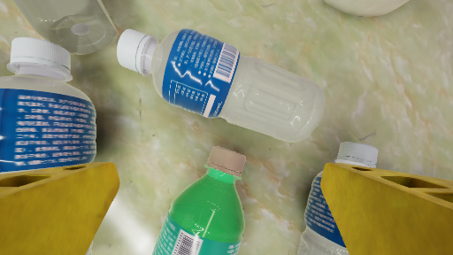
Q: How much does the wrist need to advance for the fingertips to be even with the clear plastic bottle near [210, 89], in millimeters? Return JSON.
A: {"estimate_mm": 62}
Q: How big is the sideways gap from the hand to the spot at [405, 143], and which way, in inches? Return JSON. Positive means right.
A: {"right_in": 9.2}
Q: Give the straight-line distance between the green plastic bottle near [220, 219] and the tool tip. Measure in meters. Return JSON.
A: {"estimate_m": 0.055}
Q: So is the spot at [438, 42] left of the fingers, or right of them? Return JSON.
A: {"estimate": "right"}
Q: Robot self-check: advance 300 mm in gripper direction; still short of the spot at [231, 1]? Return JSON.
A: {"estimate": false}
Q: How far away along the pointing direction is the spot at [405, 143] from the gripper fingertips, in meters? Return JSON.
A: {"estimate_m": 0.137}
